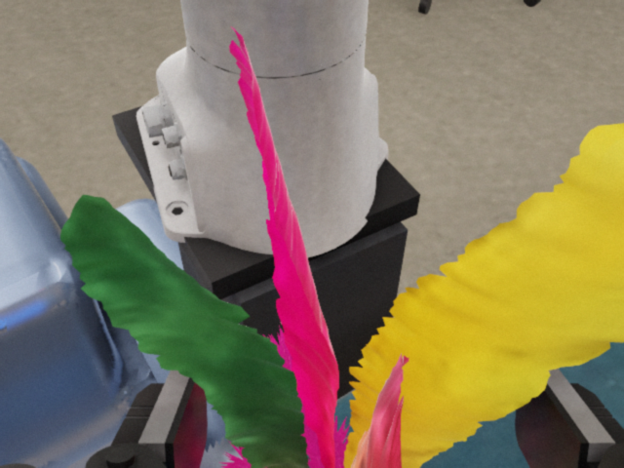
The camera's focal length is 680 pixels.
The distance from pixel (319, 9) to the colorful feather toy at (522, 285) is 264 mm.
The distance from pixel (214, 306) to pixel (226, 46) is 275 mm.
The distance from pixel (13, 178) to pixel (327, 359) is 408 mm.
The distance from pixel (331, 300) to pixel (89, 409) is 216 mm.
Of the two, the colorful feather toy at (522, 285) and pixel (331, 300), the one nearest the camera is the colorful feather toy at (522, 285).
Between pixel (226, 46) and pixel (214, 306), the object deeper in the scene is pixel (226, 46).
